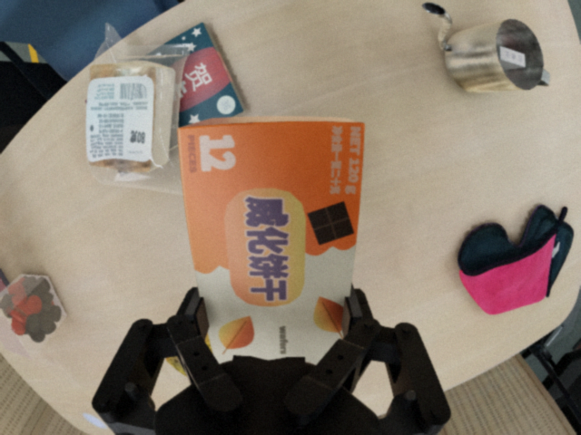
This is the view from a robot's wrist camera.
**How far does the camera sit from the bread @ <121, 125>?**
18.7 centimetres.

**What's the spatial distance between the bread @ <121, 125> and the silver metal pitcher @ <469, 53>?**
29.7 centimetres.

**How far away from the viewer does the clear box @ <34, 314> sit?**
27.6 centimetres.

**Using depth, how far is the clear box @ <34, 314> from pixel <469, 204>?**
59.5 centimetres.

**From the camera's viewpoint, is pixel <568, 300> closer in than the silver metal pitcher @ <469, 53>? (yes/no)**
No.

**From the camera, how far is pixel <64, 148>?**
25.5 centimetres.

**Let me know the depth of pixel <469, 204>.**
28.5 centimetres.

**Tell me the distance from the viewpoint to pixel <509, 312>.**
35.3 centimetres.

